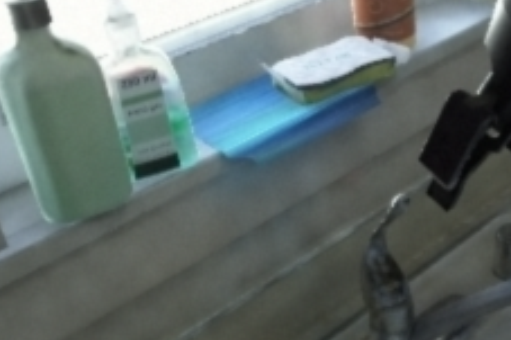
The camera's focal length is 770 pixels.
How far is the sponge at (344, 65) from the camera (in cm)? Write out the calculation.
Real span: about 14.1 cm
Opposite edges: (272, 84), (409, 50)
Apparent span = sqrt((409 - 272)^2 + (84 - 50)^2) = 141 px
Depth = focal length * real span / apparent span = 770 * 14.1 / 141 = 77.0 cm
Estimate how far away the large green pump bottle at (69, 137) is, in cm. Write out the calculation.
Real span: about 14.5 cm
Opposite edges: (31, 29), (97, 213)
Apparent span = sqrt((97 - 31)^2 + (213 - 29)^2) = 195 px
Depth = focal length * real span / apparent span = 770 * 14.5 / 195 = 57.3 cm
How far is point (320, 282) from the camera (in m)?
0.843
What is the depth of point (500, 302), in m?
0.676
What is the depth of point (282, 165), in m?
0.742
